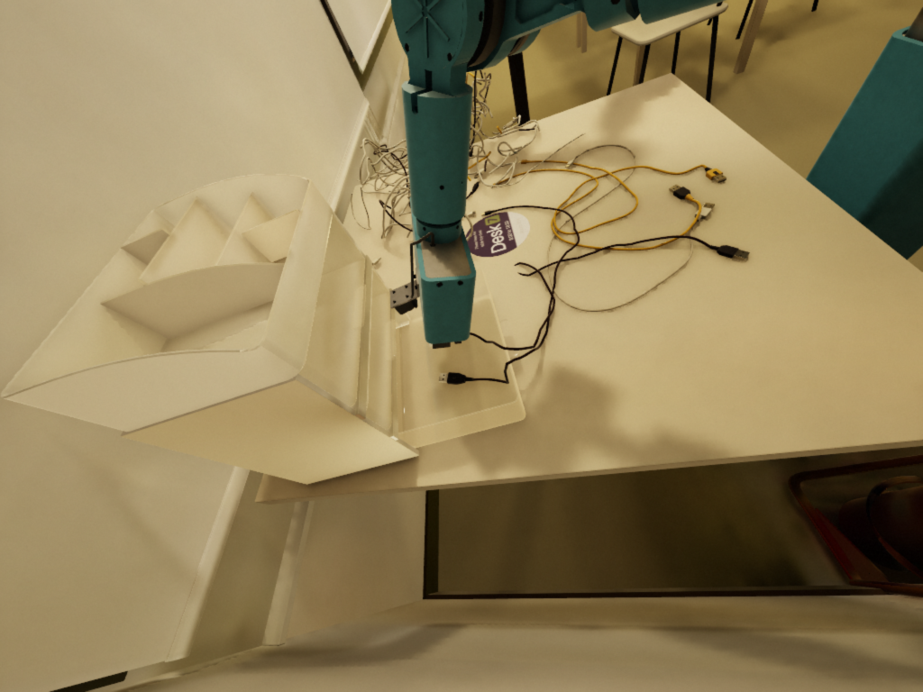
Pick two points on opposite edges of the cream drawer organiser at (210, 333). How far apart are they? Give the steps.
Physical size ≈ 29.5 cm
Edge pixels: (247, 468), (318, 189)
Size in the image = √((318 − 247)² + (468 − 189)²) = 288 px
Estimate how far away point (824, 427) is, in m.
0.282
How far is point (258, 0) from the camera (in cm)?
65.1
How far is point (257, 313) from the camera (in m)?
0.276
